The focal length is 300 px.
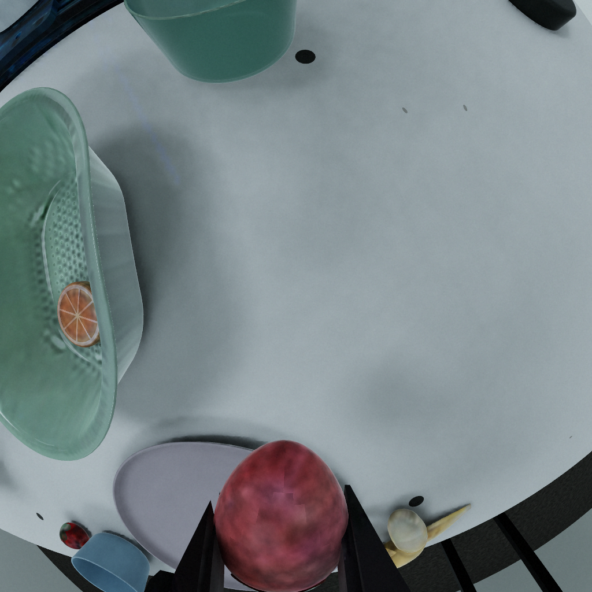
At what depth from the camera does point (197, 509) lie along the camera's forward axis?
0.24 m

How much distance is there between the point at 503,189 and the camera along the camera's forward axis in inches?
8.18

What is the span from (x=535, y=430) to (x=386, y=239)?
0.940ft

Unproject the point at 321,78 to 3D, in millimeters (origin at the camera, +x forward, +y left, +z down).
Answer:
(199, -21, -179)

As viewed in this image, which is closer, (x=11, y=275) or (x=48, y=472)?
(x=11, y=275)

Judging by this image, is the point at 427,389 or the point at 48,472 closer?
the point at 427,389

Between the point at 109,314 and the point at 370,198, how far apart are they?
189mm

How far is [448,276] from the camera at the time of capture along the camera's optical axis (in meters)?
0.22

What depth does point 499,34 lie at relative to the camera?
0.18 m

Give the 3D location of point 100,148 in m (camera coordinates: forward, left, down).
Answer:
(0.206, 0.178, -0.135)

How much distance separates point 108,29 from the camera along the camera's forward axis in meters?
0.19

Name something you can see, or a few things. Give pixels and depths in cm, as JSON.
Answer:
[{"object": "blue bowl", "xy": [100, 551], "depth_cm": 21.4}, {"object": "banana", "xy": [403, 541], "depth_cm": 21.2}]

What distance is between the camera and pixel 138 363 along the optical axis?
0.23m

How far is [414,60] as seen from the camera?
0.19 m

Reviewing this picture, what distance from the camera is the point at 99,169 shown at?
6.06 inches

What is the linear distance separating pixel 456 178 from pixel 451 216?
0.110 ft

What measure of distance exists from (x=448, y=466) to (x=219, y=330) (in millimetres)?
261

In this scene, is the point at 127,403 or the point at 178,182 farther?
the point at 127,403
